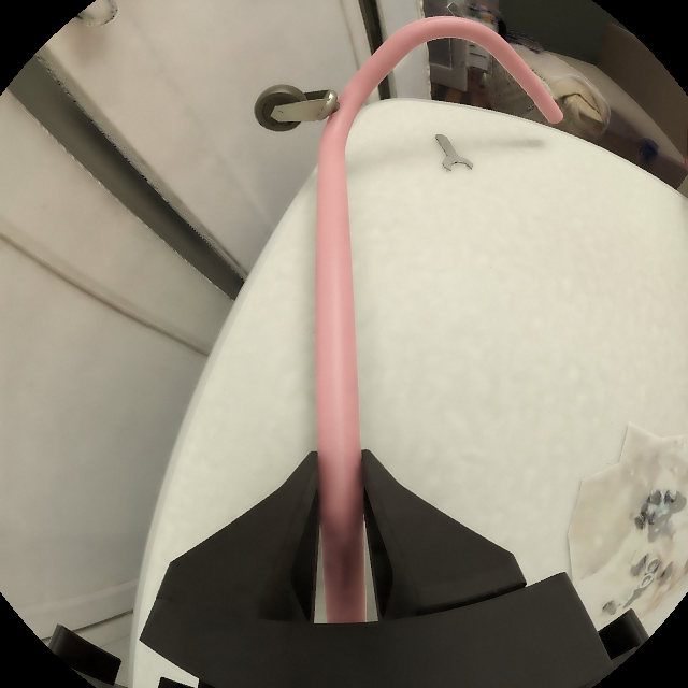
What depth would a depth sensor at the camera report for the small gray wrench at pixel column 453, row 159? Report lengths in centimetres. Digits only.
18.7
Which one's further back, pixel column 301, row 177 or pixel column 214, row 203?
pixel column 301, row 177
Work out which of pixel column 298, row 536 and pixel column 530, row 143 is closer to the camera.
pixel column 298, row 536
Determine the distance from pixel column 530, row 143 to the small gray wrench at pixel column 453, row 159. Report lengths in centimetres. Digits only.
9.2
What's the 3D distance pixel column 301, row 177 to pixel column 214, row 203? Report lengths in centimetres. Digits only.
16.9
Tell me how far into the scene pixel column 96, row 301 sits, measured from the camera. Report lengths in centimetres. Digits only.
18.4
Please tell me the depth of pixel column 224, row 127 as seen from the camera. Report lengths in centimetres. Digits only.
20.4
